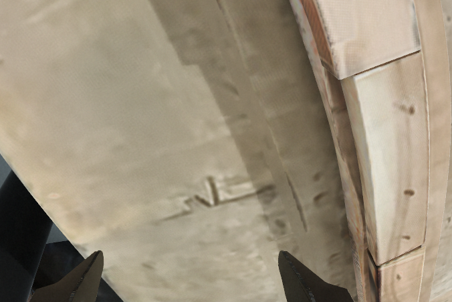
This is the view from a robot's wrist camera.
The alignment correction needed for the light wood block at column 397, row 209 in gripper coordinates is 139 mm right and 19 mm down.
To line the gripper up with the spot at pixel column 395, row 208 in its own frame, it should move 137 mm right and 18 mm down.
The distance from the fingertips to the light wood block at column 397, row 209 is 157 mm.
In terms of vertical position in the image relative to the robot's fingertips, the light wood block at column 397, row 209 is further up.
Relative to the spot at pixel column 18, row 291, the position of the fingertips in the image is higher.
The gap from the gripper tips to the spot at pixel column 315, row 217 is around 173 mm.
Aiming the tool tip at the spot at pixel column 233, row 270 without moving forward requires 40 mm right and 113 mm down.
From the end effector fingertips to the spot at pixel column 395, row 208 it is 155 mm.
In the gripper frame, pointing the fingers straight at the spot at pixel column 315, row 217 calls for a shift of 102 mm right and 54 mm down.
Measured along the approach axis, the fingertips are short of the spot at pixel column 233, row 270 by 140 mm.
